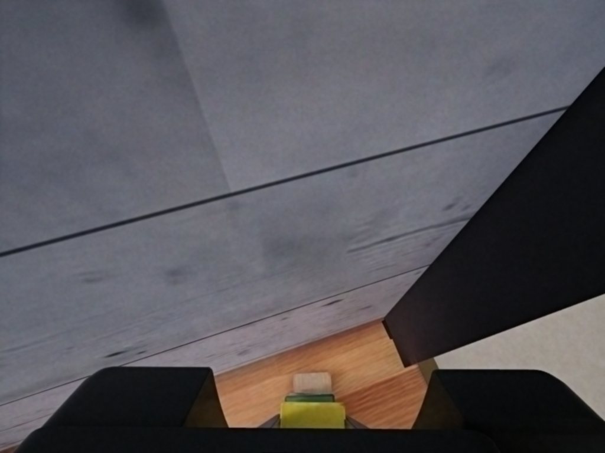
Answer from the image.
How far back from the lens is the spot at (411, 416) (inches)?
The spot at (411, 416) sits about 9.3in away.
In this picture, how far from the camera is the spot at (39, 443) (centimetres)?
I'd estimate 3.5cm.
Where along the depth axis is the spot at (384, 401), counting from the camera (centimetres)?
The depth is 24.2cm.
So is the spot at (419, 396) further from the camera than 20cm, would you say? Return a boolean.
True
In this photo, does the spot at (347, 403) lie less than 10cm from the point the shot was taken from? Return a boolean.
False
